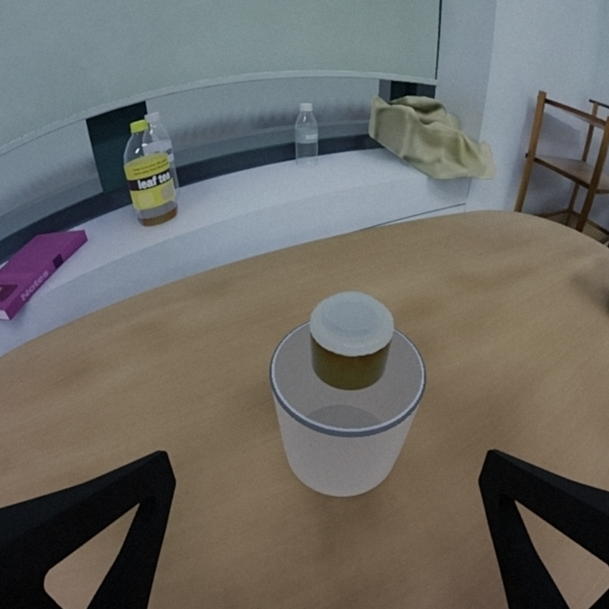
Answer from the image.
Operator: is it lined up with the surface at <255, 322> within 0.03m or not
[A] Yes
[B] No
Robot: [B]
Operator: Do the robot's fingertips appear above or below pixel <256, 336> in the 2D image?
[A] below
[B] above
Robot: [A]
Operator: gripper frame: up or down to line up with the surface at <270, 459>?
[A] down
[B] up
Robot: [A]
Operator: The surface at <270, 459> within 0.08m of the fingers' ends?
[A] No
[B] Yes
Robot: [A]
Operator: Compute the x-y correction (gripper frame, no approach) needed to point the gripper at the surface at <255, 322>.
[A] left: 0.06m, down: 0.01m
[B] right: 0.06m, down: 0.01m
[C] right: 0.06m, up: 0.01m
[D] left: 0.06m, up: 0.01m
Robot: [A]
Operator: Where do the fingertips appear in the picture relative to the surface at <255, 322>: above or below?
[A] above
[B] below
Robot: [B]
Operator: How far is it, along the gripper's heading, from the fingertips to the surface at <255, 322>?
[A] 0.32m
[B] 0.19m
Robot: [B]
